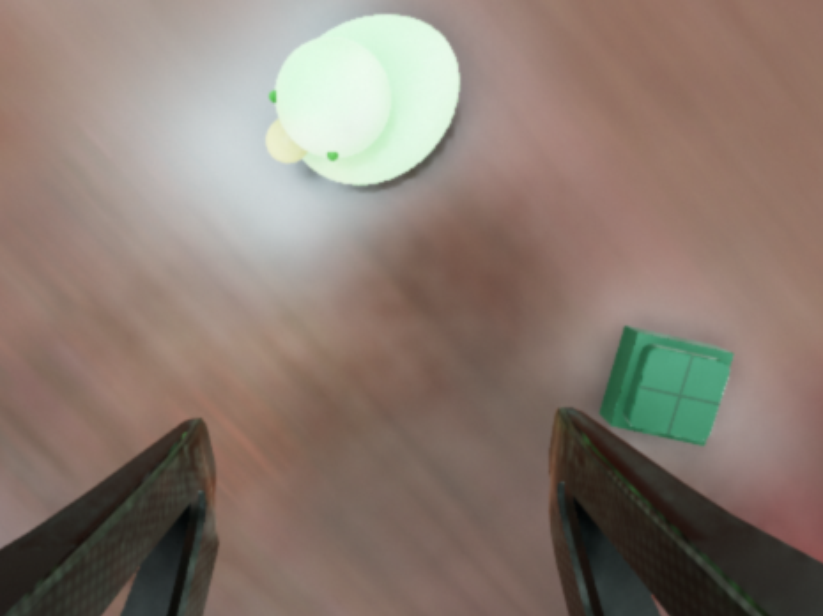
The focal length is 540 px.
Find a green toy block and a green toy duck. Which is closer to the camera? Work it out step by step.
Green toy block: at (673, 385), depth ≈ 16.5 cm
Green toy duck: at (337, 101), depth ≈ 12.2 cm
Depths: 12.2 < 16.5
Answer: green toy duck
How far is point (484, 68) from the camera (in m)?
0.167
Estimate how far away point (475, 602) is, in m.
0.191
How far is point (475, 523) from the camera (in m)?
0.187
